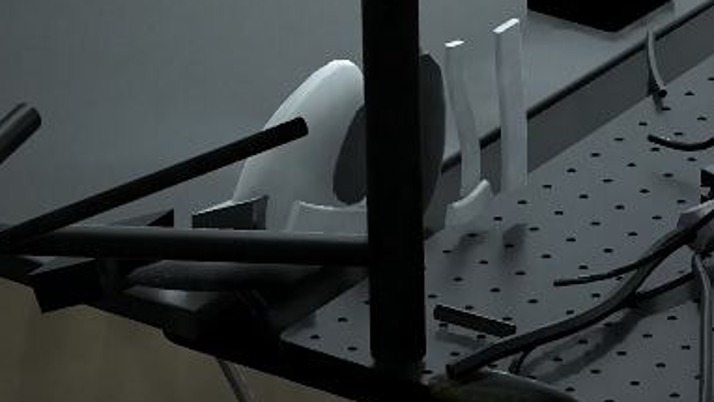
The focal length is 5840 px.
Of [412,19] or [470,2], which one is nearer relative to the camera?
[412,19]

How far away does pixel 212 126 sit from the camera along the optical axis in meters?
4.09

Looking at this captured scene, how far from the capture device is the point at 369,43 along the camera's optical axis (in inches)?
142.98

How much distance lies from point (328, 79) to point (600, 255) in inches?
8.50

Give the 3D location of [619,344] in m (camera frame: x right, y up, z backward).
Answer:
(0.169, -0.093, -3.756)

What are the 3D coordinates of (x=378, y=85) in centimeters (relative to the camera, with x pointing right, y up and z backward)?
(1.3, 7.2, -364.0)

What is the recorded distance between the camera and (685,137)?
4039mm

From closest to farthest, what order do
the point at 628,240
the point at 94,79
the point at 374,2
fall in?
the point at 374,2, the point at 628,240, the point at 94,79

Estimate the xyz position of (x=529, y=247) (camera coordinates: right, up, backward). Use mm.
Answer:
(115, -31, -3890)

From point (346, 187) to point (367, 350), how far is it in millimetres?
137

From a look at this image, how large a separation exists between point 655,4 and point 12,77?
1.558 feet

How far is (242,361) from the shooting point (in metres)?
3.82

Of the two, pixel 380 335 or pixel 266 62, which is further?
pixel 266 62

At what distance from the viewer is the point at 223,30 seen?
4.24 meters

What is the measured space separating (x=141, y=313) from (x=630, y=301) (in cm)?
32.7

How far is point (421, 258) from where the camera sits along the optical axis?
3.70 m

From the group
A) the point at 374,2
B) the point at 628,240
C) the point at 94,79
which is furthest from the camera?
the point at 94,79

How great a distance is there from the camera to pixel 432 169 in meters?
3.92

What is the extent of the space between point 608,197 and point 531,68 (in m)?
0.23

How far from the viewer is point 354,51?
4.20m

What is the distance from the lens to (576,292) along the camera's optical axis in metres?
3.83

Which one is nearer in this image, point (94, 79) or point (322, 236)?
point (322, 236)

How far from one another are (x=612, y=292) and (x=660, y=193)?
0.681 ft
